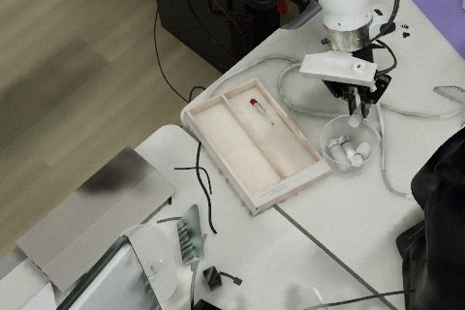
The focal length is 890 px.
width of the wooden tray at pixel (284, 150)?
approximately 0.19 m
distance camera the flat rectangular slab at pixel (57, 243)
approximately 1.74 m
